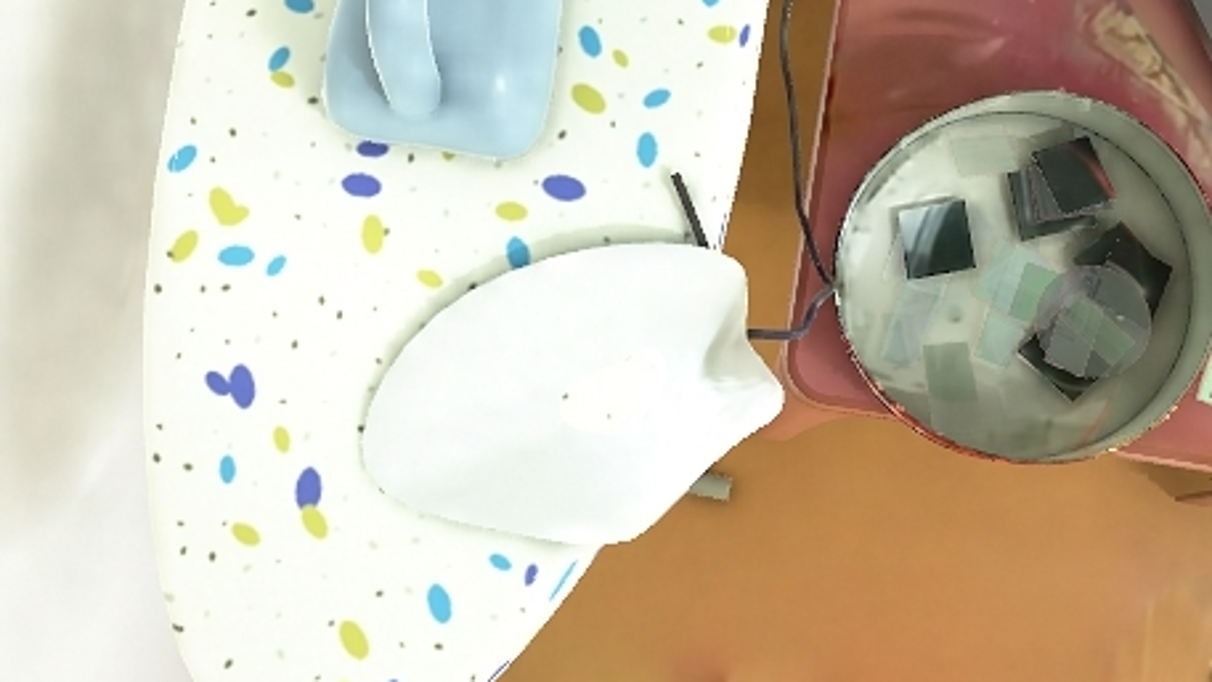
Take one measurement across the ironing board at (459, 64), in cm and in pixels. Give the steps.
Physical size ~ 33.6 cm
Endpoints: (180, 26), (752, 104)
Size in the image = sqrt((752 - 180)**2 + (104 - 26)**2) = 577 px
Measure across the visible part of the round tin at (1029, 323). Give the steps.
Physical size ~ 27.2 cm
Endpoints: (1029, 90), (1029, 464)
Size in the image = 464 - 90 = 374 px
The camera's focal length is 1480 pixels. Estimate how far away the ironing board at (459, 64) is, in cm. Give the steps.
Distance from the camera = focal length * physical size / size in the image = 1480 * 33.6 / 577 = 86.2 cm
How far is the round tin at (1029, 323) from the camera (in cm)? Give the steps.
Distance from the camera = focal length * physical size / size in the image = 1480 * 27.2 / 374 = 107.6 cm
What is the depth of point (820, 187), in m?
1.130
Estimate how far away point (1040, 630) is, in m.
1.593
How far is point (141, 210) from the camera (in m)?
1.151
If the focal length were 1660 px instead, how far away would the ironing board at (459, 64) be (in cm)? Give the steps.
Distance from the camera = focal length * physical size / size in the image = 1660 * 33.6 / 577 = 96.7 cm
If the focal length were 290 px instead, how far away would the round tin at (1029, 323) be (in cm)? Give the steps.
Distance from the camera = focal length * physical size / size in the image = 290 * 27.2 / 374 = 21.1 cm
